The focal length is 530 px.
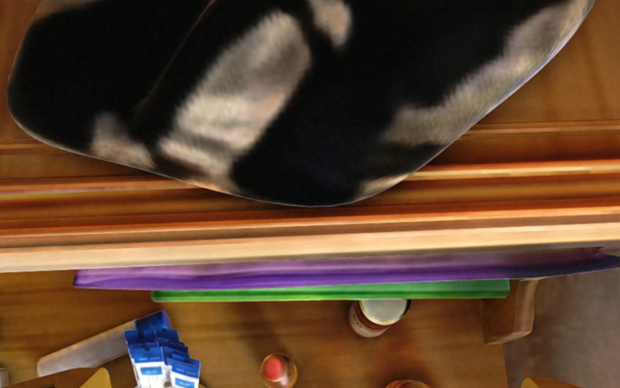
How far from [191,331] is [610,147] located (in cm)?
48.1

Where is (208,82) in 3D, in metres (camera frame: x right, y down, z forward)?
(-0.020, -0.022, 0.107)

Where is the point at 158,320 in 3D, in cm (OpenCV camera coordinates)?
(-14.8, 12.3, 52.1)

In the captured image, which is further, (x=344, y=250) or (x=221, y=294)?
(x=221, y=294)

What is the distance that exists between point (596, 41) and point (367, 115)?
8.1 cm

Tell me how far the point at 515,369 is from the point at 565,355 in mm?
150

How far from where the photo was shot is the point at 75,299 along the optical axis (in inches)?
21.85

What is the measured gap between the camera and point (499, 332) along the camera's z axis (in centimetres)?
49.2

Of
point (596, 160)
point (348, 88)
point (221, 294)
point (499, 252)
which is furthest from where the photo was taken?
point (221, 294)

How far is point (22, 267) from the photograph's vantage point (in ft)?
0.467

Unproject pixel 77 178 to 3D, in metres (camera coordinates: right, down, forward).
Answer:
(-0.055, -0.004, 0.127)

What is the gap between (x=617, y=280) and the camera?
44.1 centimetres

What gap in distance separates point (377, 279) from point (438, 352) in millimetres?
249

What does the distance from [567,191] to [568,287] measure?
0.455m

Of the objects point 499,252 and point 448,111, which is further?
point 499,252

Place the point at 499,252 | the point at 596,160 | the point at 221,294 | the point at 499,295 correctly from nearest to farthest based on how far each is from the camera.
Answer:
the point at 596,160 < the point at 499,252 < the point at 499,295 < the point at 221,294

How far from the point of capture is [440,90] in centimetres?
10.6

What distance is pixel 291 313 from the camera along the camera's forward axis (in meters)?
0.549

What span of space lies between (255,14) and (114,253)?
6.8 cm

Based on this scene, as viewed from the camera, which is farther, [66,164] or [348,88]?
[66,164]

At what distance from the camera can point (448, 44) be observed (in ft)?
0.347

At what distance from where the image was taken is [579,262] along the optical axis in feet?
1.061

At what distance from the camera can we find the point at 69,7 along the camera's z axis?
11.9 centimetres
